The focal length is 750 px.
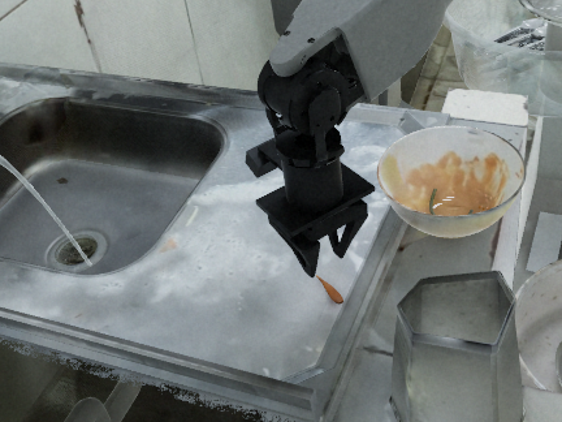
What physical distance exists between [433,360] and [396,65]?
0.875ft

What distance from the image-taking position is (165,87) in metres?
1.24

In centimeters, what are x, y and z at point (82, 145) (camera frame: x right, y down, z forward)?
(-34.8, -11.5, 131.9)

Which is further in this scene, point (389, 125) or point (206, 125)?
point (206, 125)

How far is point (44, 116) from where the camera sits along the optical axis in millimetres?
1291

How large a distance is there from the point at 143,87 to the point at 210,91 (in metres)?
0.12

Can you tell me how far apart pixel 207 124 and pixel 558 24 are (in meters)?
0.61

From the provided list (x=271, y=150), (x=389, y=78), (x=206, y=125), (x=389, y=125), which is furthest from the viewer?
(x=206, y=125)

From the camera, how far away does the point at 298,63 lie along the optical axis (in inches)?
25.20

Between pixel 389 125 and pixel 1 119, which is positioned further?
pixel 1 119

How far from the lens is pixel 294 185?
718mm

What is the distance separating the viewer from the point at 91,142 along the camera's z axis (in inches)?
51.39

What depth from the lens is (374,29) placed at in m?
0.65

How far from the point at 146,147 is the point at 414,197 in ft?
1.69

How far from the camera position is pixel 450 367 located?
0.61 metres

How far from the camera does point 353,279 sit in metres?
0.87

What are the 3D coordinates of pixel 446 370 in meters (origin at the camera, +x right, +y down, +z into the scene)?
(0.137, 0.132, 0.618)
